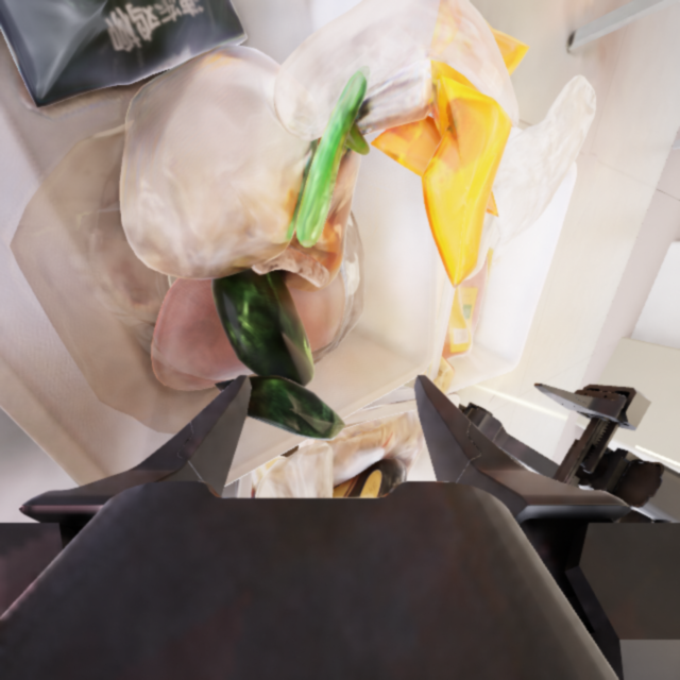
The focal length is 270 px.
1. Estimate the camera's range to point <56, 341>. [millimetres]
195 millimeters
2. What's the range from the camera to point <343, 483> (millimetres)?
408 millimeters
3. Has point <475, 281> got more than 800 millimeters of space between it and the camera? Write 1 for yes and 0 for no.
0
